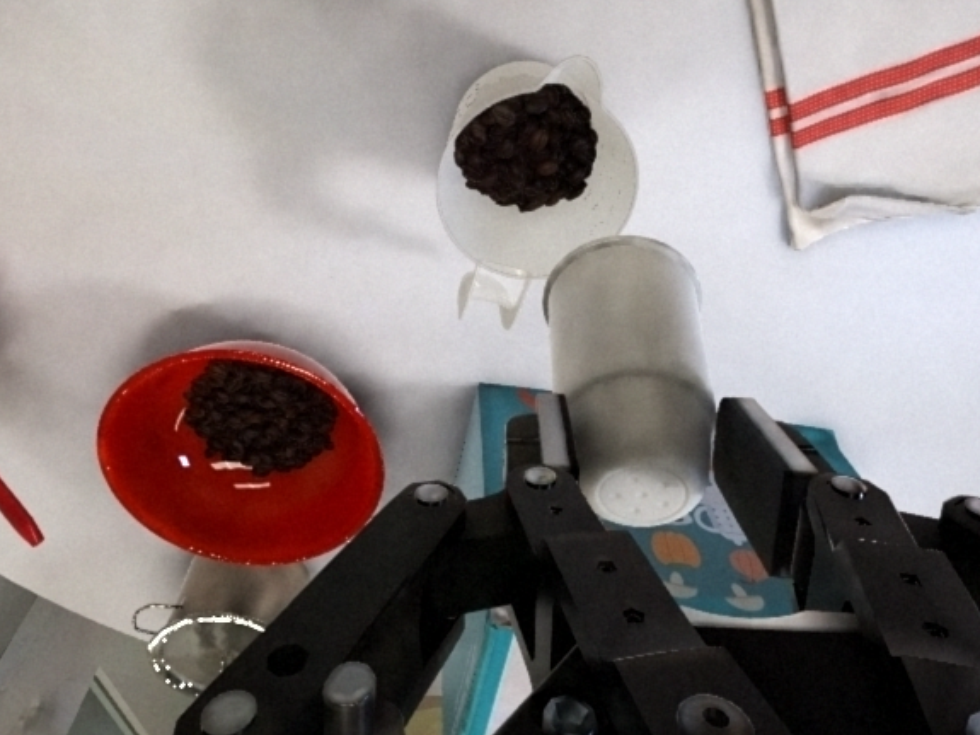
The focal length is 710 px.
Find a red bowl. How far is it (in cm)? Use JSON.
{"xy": [171, 471], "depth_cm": 44.6}
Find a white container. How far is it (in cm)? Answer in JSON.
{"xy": [639, 389], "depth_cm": 15.7}
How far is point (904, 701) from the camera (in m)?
0.072
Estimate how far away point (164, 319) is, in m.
0.423
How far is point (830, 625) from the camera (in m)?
0.091
